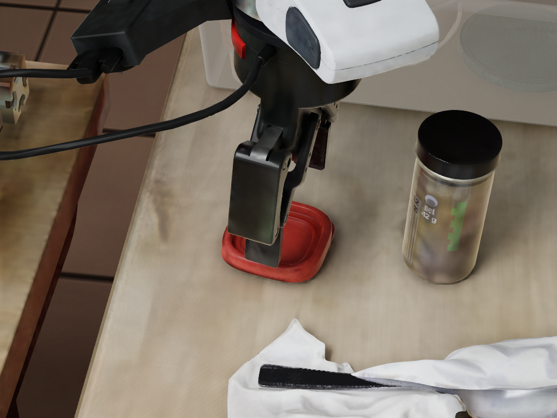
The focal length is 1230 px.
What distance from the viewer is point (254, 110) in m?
0.89

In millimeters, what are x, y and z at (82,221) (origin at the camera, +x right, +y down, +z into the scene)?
(-328, 21, 2066)

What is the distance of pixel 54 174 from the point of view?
2.990 ft

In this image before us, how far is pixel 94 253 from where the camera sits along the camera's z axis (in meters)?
2.02

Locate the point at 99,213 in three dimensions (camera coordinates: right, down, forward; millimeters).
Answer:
(-303, 8, 2081)

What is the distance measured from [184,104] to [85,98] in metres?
0.12

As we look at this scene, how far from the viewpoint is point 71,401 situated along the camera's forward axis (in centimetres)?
180.4

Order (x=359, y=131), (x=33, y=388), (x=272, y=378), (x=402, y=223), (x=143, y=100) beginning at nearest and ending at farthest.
(x=272, y=378)
(x=402, y=223)
(x=359, y=131)
(x=33, y=388)
(x=143, y=100)

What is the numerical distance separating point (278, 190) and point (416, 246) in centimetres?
13.2

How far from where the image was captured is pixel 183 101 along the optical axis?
89.8cm

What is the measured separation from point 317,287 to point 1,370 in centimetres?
20.8

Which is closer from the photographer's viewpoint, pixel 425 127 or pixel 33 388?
pixel 425 127

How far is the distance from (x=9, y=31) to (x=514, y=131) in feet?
5.66

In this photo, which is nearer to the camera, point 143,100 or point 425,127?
point 425,127

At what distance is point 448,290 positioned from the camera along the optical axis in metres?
0.78

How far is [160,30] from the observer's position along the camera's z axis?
636 mm

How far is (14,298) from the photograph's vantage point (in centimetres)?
82.5

